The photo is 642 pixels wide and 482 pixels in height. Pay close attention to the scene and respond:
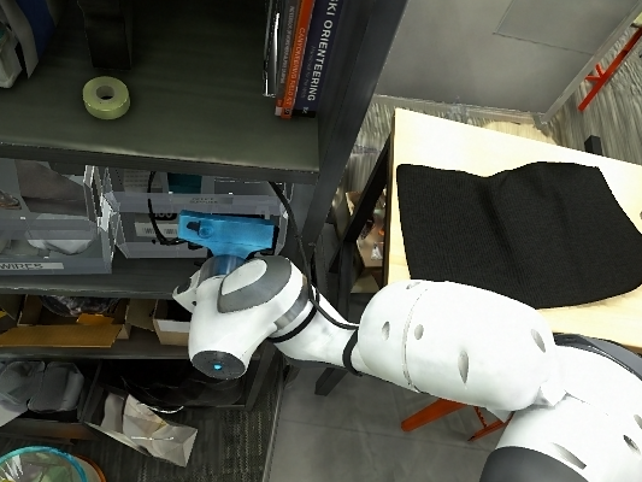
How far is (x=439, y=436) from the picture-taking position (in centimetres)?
193.3

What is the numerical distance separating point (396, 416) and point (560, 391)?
163.2 centimetres

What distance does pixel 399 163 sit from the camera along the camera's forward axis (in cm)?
128.9

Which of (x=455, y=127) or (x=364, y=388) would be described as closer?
(x=455, y=127)

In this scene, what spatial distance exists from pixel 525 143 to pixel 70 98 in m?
1.215

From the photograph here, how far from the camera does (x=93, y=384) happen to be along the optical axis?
1.420 meters

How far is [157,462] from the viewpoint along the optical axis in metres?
1.718

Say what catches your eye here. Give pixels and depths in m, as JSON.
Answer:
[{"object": "stool", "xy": [423, 418], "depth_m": 1.755}, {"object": "black cloth", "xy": [531, 209], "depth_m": 1.291}, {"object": "whitish bag", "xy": [116, 403], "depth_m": 1.567}]

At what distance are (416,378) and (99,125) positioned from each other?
1.401ft

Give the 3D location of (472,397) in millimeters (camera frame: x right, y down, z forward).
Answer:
(128, 132, 420)

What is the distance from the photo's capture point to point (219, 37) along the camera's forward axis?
2.172 ft

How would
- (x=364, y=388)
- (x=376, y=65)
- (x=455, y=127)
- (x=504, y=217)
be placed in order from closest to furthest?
(x=376, y=65) → (x=504, y=217) → (x=455, y=127) → (x=364, y=388)

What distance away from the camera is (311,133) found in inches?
24.18

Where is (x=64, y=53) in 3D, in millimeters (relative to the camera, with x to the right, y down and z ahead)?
(-298, -218, 600)

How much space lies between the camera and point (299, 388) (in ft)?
6.305

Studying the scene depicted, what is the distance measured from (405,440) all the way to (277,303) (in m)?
1.492

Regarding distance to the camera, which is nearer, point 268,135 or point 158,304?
point 268,135

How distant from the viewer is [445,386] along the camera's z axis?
1.419 feet
